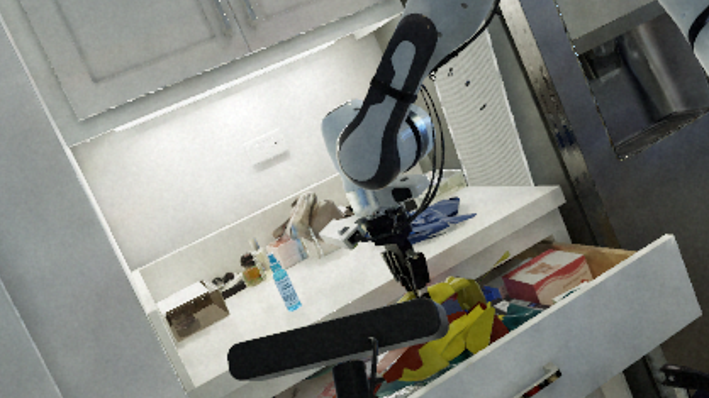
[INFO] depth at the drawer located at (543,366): 1.10 m
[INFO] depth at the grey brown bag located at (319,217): 1.72 m
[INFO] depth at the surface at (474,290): 1.24 m
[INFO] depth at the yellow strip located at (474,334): 1.15 m
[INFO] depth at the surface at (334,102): 1.98 m
